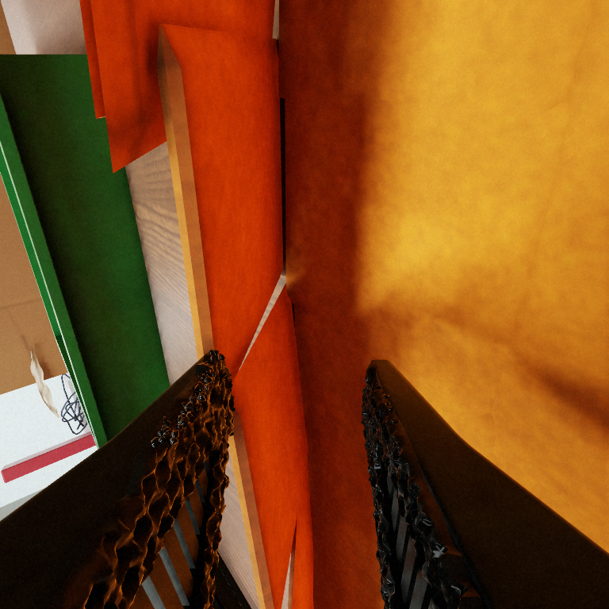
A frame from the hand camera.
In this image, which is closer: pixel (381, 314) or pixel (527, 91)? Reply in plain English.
The nearer one is pixel (527, 91).
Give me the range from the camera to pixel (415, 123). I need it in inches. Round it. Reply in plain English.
I'd estimate 4 inches.
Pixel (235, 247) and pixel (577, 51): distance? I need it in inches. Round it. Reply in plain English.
Around 3 inches.
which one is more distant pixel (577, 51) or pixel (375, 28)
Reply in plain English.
It's pixel (375, 28).
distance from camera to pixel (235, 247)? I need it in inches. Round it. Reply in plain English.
Depth: 4 inches.
